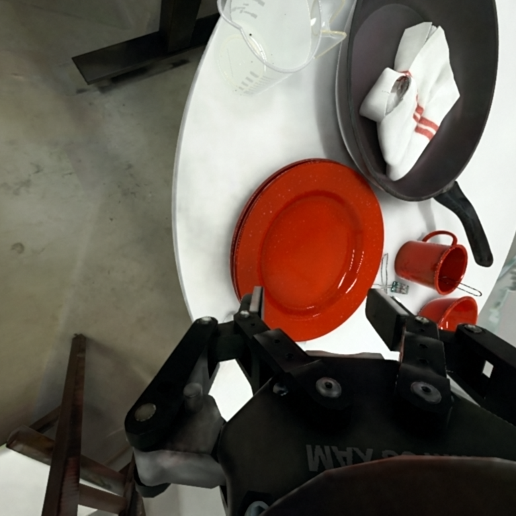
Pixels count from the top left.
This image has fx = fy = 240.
Centering the tool tip on the red mug at 436,261 calls for a sideways translation of 9.6 in right.
The red plate at 333,243 is located 8.6 in from the end effector's fingertips.
Relative to the jaws and in their own frame, the white red striped towel at 410,124 is 6.9 in right, 6.6 in up and 10.1 in forward.
Relative to the jaws, the side-to-side position of the spot at 256,236 is 1.9 in left.
Straight-line range from the fingertips to the spot at 330,173: 8.2 in.
